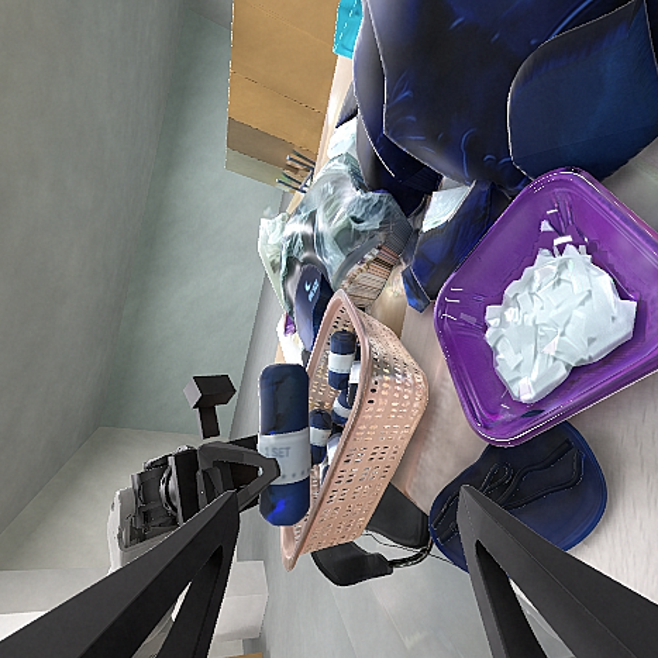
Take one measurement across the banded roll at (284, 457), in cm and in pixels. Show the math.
True span ≈ 13.2 cm
Opposite edges: (284, 363), (284, 526)
Span in the image = 526 − 363 = 163 px
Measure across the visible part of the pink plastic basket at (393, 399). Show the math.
True span ≈ 32.6 cm
Opposite edges: (311, 552), (386, 327)
Span in the image = √((386 − 311)² + (552 − 327)²) = 237 px
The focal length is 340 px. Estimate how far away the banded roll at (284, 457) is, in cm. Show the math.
Depth = focal length × true span / span in the image = 340 × 13.2 / 163 = 27.5 cm
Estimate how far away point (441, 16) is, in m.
0.296
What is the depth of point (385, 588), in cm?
164.1
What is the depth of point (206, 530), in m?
0.084
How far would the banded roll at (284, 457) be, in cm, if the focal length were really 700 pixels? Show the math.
Depth = focal length × true span / span in the image = 700 × 13.2 / 163 = 56.7 cm
